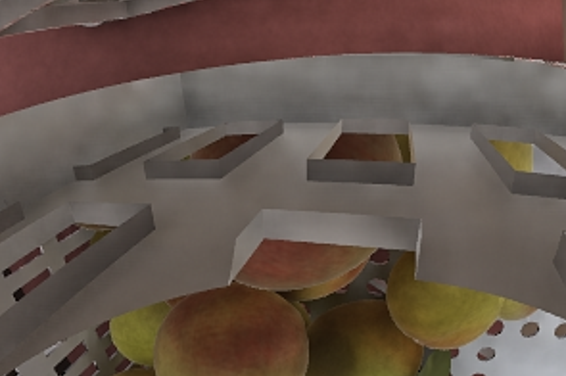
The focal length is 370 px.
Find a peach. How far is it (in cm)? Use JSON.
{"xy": [210, 363], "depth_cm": 10.2}
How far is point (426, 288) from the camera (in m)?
0.115
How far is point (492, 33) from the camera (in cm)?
20.0
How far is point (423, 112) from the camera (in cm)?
4.8
